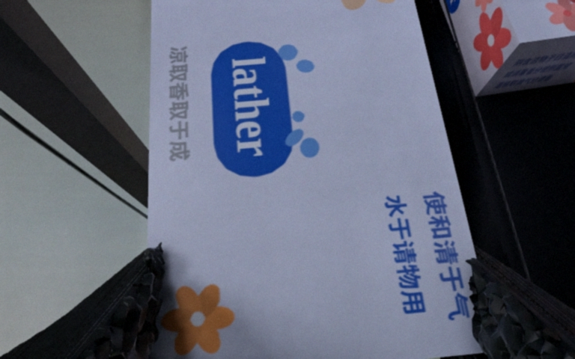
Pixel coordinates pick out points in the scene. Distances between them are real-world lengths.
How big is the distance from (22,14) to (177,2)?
241mm

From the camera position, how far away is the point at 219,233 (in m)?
0.073

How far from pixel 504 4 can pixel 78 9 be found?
1831 millimetres

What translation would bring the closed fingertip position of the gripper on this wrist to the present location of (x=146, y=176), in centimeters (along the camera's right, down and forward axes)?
(-18.1, -1.9, 40.2)

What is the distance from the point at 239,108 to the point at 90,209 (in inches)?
54.51

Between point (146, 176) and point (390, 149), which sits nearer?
point (390, 149)

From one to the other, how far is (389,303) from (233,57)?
5.9 centimetres

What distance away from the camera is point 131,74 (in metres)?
1.482

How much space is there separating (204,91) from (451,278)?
0.061 metres

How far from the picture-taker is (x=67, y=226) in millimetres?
1284

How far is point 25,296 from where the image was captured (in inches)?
47.60

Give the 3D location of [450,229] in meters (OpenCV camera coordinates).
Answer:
(0.030, 0.009, 0.074)

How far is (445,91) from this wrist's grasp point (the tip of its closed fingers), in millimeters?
105

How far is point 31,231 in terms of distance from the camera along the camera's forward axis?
127.8 cm

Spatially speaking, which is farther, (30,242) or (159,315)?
(30,242)

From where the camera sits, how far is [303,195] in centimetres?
7.6

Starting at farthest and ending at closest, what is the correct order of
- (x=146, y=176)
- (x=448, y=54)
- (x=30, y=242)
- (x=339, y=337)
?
(x=30, y=242), (x=146, y=176), (x=448, y=54), (x=339, y=337)

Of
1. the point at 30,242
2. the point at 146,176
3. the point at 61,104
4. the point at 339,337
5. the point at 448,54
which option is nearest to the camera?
the point at 339,337

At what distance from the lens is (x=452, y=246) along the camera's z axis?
7.3 centimetres

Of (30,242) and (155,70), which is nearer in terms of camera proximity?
(155,70)

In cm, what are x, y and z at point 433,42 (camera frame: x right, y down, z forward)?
(6.2, -5.9, 16.8)

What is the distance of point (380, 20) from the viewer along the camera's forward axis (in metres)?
0.088

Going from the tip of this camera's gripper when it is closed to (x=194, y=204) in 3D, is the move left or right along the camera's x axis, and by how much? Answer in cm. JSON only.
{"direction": "left", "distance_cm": 2.3}

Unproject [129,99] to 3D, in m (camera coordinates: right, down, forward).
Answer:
(-0.579, -0.296, 1.445)

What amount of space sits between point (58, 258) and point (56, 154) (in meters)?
0.933

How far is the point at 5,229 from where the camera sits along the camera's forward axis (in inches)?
50.44

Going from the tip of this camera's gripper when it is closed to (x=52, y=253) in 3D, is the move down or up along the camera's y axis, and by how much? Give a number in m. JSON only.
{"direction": "down", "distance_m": 0.221}
